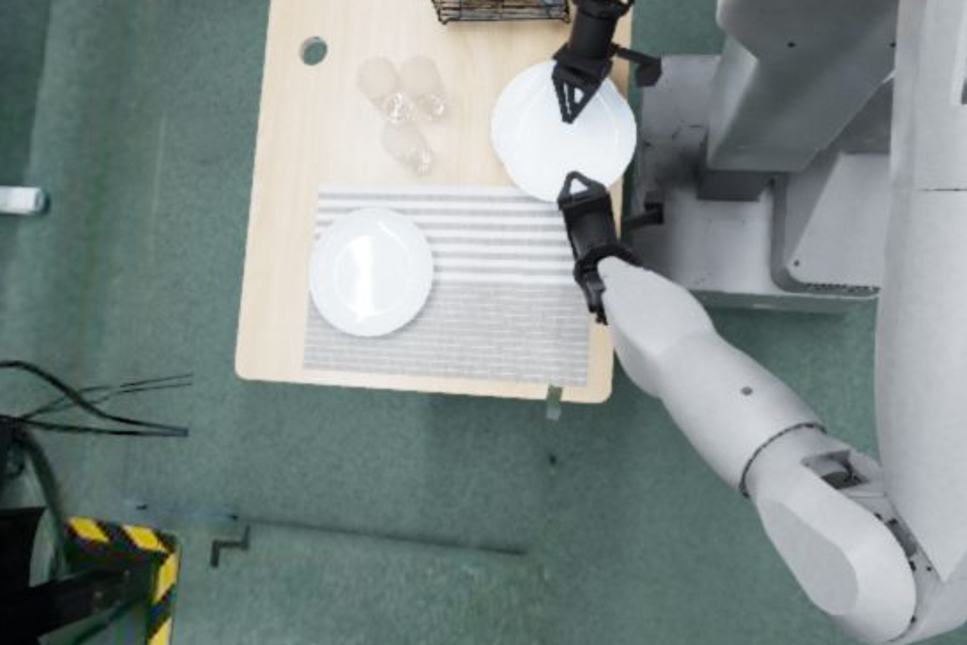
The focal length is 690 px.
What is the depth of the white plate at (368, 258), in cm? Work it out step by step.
Actual span: about 20.0 cm
Edges: (371, 208), (371, 335)
Span in pixels = 335 - 208 = 127 px
Depth = focal length * actual span / span in pixels = 690 * 20.0 / 127 = 108.7 cm
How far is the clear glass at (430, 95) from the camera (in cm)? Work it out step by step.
Actual span: about 11.2 cm
Edges: (406, 58), (446, 118)
Span in pixels = sqrt((446 - 406)^2 + (118 - 58)^2) = 72 px
Depth = focal length * actual span / span in pixels = 690 * 11.2 / 72 = 107.3 cm
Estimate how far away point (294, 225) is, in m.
1.123
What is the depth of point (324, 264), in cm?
109.6
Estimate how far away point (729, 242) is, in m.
1.404
